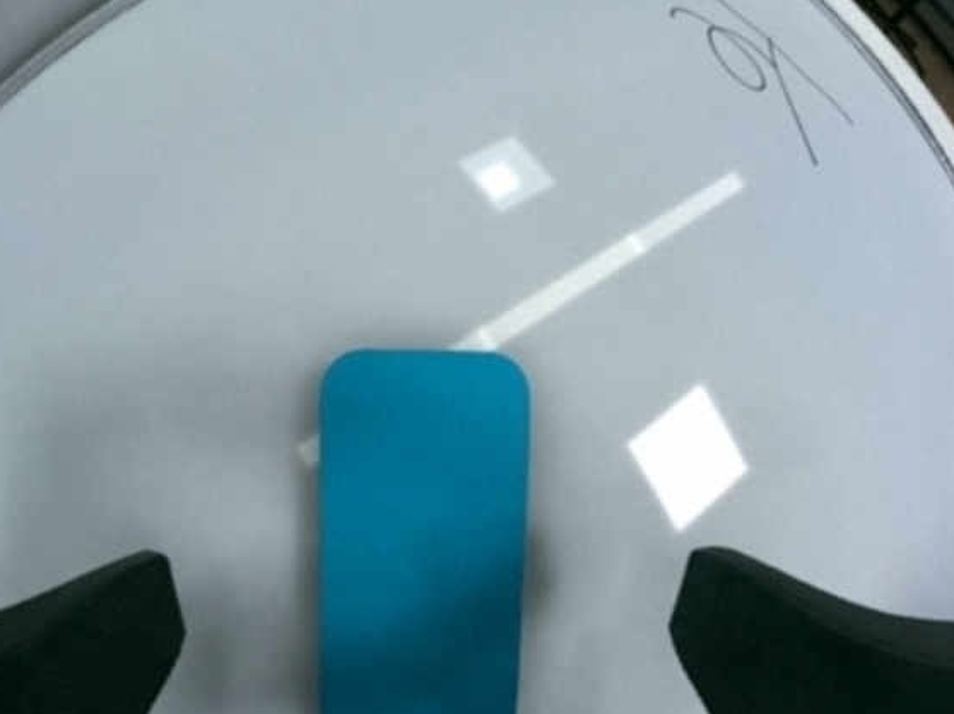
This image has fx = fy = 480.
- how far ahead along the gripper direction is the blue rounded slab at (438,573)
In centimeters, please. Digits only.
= 2.0
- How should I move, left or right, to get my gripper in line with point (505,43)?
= right
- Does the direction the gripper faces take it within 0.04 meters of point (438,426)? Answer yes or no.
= Yes.
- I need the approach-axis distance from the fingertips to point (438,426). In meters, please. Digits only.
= 0.031
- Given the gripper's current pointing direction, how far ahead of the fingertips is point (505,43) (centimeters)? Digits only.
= 9.2
